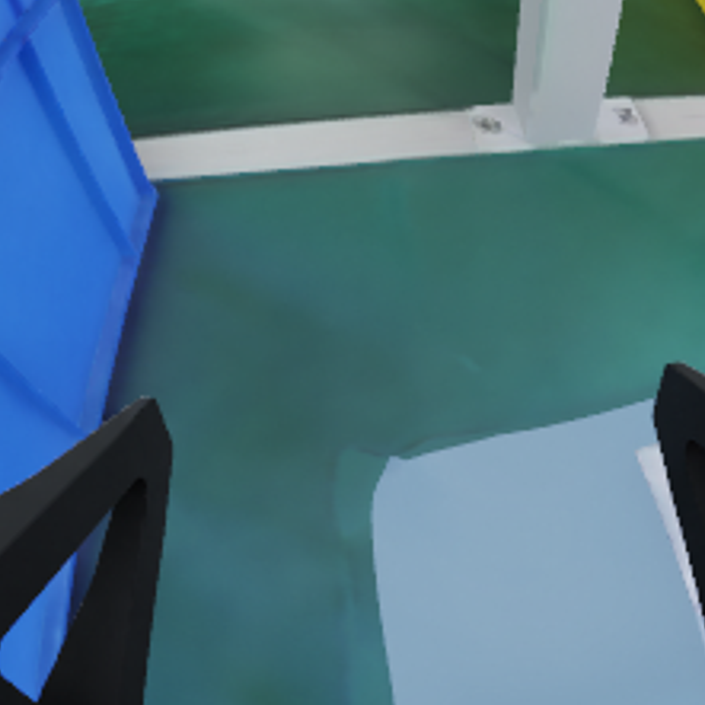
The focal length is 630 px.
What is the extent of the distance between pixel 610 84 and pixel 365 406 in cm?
25.8

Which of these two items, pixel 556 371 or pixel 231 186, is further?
pixel 231 186

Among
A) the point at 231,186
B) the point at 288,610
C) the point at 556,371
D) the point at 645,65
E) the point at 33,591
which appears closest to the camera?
the point at 33,591

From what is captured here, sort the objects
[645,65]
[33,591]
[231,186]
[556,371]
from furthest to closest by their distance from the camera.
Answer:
[645,65] > [231,186] > [556,371] > [33,591]

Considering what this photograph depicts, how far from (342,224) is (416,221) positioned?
37 mm

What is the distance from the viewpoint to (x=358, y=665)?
0.21 m

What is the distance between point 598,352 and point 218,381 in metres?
0.17

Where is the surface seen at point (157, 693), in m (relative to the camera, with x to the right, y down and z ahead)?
(-0.072, 0.134, 0.213)

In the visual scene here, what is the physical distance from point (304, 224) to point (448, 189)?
76mm

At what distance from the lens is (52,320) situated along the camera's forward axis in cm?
24.2

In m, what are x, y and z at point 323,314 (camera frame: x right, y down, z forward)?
(-0.013, -0.017, 0.286)

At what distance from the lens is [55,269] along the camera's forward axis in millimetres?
243

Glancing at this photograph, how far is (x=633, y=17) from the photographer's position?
38.1 cm

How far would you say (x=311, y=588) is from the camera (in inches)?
9.05

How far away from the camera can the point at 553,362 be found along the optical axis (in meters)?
0.26

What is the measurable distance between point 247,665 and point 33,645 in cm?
8.3

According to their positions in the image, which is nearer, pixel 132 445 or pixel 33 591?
pixel 33 591

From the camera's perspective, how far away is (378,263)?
0.974 feet

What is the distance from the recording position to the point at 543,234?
295mm

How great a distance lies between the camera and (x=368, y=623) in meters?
0.22

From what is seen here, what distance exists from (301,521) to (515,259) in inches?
6.01

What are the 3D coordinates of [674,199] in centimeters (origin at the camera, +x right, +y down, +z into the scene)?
(17.0, -7.3, 29.5)
